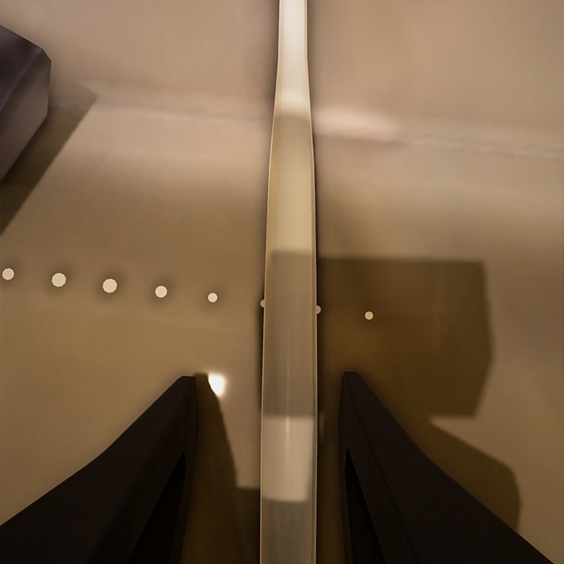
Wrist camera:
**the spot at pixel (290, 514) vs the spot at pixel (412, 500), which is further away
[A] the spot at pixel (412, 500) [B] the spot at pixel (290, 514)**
B

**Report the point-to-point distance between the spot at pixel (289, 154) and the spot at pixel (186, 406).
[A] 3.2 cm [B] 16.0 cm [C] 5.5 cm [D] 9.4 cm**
C

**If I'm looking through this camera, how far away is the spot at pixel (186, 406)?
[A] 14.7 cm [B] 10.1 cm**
B

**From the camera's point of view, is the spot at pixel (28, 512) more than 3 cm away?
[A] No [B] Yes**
B

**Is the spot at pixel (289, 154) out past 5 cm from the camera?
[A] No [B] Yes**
B

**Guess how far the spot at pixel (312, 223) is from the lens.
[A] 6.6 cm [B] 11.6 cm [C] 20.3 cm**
B

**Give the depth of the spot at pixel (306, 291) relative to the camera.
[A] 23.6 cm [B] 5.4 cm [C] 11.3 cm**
C

